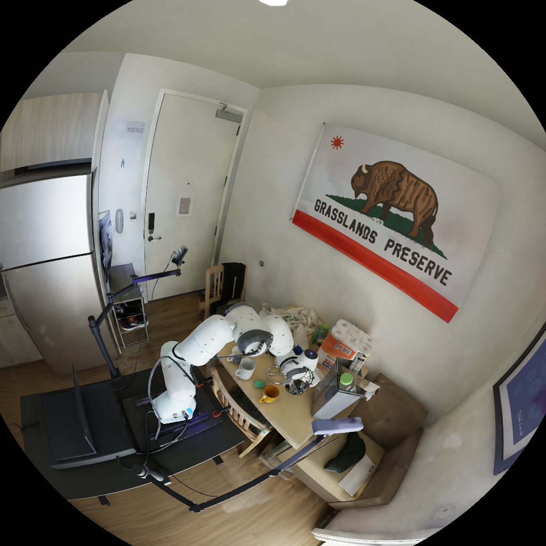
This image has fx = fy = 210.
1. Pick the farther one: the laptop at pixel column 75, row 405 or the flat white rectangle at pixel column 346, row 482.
The flat white rectangle.
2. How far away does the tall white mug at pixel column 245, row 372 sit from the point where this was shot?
109.0cm.
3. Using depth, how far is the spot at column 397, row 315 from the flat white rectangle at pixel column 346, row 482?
121.4cm.
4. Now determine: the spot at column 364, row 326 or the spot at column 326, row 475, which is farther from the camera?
The spot at column 364, row 326.
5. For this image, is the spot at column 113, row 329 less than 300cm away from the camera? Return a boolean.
True
